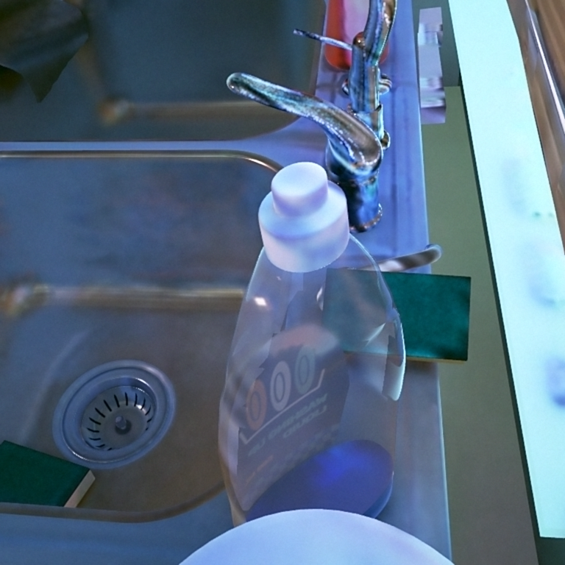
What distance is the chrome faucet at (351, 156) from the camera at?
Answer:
Roughly 46.3 cm
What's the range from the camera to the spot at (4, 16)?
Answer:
Roughly 82.6 cm
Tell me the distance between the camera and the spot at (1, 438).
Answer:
Roughly 64.1 cm
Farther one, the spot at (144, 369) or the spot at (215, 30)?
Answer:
The spot at (215, 30)
